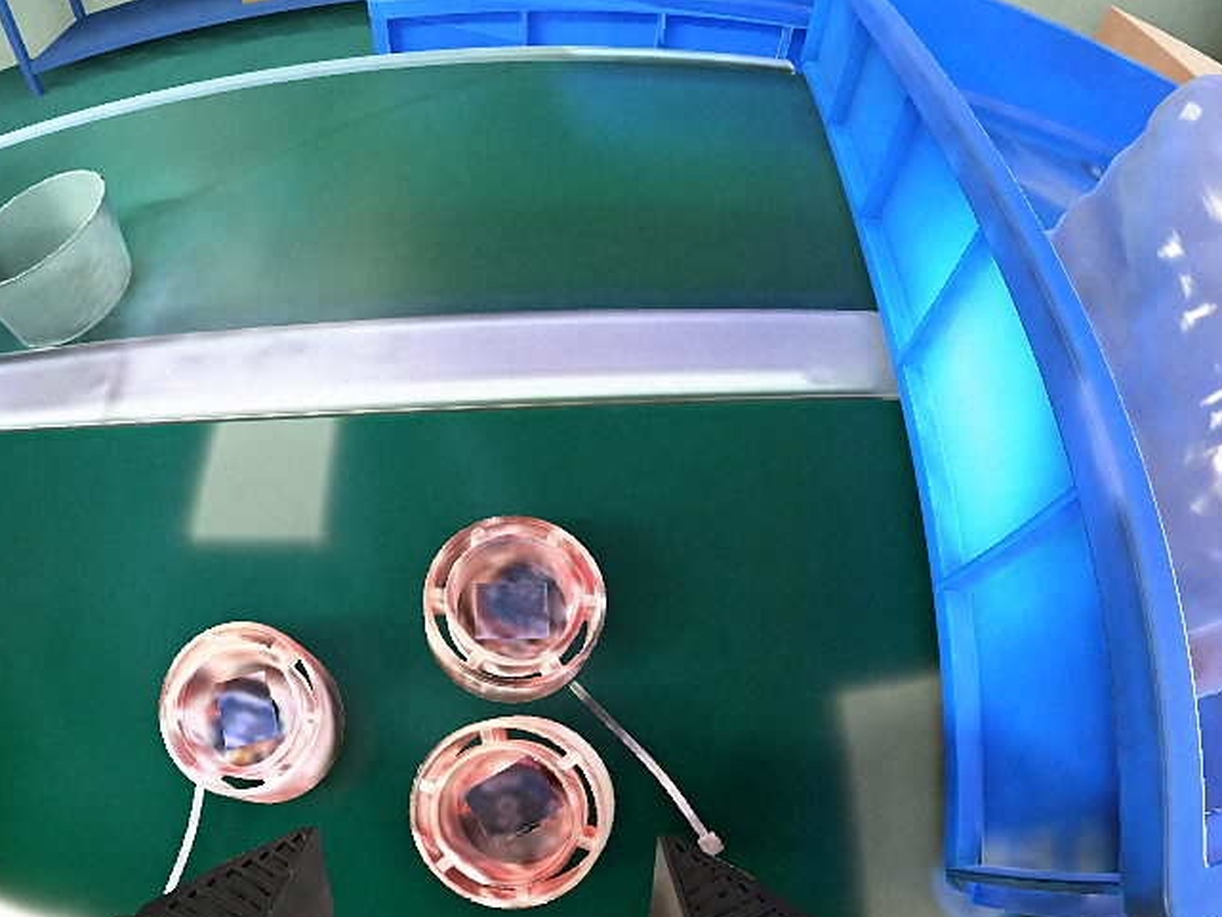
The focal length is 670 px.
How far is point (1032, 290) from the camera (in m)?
0.17
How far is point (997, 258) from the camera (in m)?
0.19
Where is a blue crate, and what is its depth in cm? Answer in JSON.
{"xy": [1005, 426], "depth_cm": 19.7}
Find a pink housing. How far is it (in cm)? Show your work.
Position in the image: (529, 614)
Endpoints: (514, 516), (514, 701)
Size in the image = 701 − 516 = 185 px
Physical size ≈ 5.8 cm
Distance from the camera = focal length × physical size ÷ size in the image = 670 × 5.8 ÷ 185 = 21.0 cm
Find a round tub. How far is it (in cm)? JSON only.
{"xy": [25, 252], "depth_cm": 30.8}
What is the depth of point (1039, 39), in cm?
36.0
